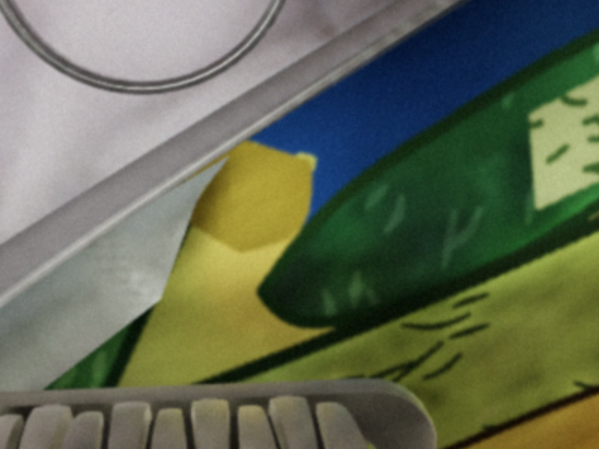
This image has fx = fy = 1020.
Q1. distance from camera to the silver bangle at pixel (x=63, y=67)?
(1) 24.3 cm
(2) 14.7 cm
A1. (2)

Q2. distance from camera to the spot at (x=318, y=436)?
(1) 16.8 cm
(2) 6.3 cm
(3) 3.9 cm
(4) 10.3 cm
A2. (4)

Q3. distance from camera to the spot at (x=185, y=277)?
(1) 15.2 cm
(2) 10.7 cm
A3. (1)

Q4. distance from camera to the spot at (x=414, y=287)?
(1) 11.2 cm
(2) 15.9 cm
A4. (2)

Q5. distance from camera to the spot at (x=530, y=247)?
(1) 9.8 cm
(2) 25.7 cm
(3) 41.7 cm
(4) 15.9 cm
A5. (4)

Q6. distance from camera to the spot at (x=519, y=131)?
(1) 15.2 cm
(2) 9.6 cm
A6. (1)

